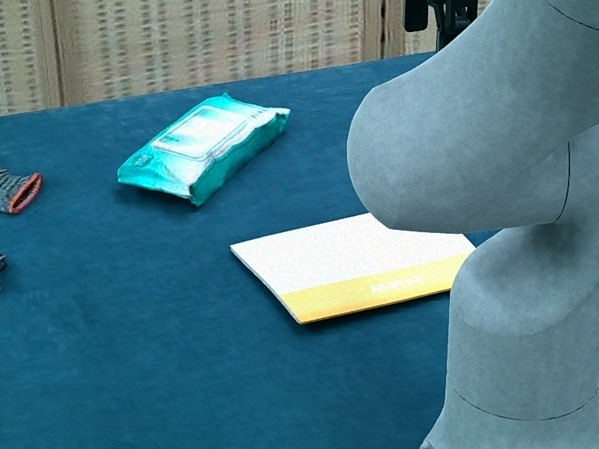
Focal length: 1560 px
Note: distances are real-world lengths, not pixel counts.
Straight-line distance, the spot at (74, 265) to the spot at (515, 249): 0.59 m.
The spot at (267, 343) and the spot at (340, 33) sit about 1.04 m from each other.
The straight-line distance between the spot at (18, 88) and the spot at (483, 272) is 1.38 m.
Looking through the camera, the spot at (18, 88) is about 2.32 m away.
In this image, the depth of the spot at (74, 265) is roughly 1.54 m.
